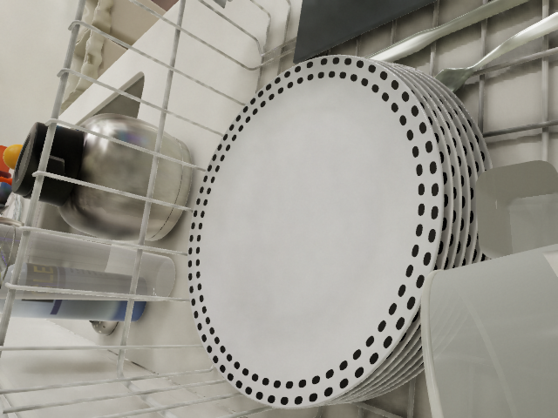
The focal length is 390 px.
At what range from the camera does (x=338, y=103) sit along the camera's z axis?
28.6 centimetres

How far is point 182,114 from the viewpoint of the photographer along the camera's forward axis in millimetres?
587

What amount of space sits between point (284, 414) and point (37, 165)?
0.359 meters

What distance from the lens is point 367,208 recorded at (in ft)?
0.824

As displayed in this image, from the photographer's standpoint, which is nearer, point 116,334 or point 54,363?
point 54,363

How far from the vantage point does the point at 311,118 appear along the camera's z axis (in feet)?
1.016

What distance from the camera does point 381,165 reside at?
248mm

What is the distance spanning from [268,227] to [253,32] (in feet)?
0.958

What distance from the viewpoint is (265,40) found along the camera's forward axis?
457 mm

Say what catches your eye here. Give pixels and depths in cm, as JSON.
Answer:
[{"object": "plate", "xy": [270, 317], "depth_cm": 29.5}, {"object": "knife", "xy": [405, 47], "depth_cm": 29.7}, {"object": "spoon", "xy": [543, 27], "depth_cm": 22.6}, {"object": "white wire dish rack", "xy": [152, 181], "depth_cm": 38.7}]

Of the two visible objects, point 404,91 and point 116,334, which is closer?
point 404,91

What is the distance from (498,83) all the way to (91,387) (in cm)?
43.6

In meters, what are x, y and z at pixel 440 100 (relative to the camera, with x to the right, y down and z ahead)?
(0.098, -0.066, 0.237)

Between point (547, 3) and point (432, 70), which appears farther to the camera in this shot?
point (432, 70)

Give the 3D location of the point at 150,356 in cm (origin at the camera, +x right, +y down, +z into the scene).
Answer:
(-16.3, 18.7, 49.2)

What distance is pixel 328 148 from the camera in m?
0.290

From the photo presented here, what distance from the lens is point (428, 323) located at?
0.117m

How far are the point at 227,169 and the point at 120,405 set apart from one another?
231mm
